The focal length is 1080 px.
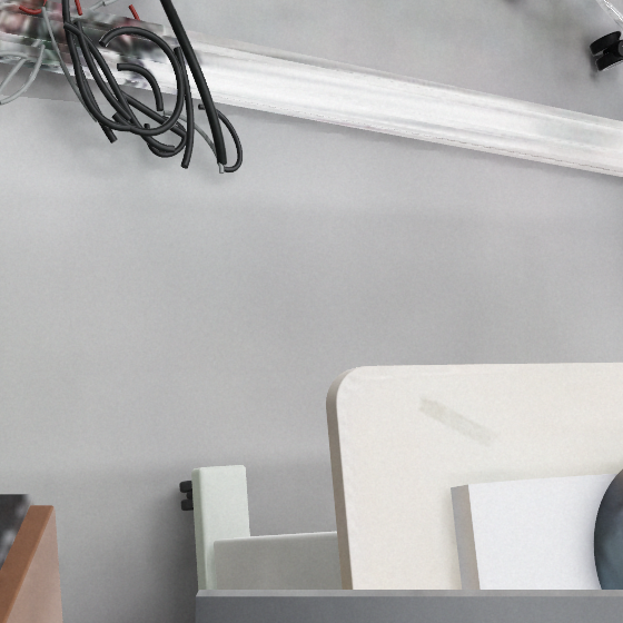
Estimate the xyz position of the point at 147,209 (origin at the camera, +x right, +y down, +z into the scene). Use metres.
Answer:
(-0.208, -0.128, 1.368)

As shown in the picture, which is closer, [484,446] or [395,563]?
[395,563]

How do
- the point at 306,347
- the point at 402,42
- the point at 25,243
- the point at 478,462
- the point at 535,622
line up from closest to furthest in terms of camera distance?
1. the point at 535,622
2. the point at 478,462
3. the point at 25,243
4. the point at 306,347
5. the point at 402,42

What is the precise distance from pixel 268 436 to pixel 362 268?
0.280 metres

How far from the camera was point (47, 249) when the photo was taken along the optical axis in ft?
4.248

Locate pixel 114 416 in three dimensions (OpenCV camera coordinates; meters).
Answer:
(-0.239, 0.127, 1.288)

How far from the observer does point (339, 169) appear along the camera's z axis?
1518 millimetres

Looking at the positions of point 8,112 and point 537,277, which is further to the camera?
point 537,277

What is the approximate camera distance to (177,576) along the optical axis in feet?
4.205

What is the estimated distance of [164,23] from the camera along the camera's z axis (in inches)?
56.57

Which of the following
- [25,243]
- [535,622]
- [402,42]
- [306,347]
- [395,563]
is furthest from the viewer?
[402,42]

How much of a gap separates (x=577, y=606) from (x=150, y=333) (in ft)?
4.329

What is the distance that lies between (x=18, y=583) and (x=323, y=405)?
51.78 inches

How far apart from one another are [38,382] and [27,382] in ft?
0.043

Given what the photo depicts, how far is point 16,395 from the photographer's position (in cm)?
123.8

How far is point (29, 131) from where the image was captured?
1.317m

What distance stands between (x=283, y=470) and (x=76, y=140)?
490 millimetres

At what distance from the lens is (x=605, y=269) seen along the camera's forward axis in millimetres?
1712

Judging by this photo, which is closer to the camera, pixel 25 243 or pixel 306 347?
pixel 25 243

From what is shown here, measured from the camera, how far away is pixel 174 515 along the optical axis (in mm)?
1297

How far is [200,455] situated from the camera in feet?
4.363

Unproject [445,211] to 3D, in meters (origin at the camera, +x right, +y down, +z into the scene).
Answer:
(0.194, -0.143, 1.589)

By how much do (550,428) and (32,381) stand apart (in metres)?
0.673
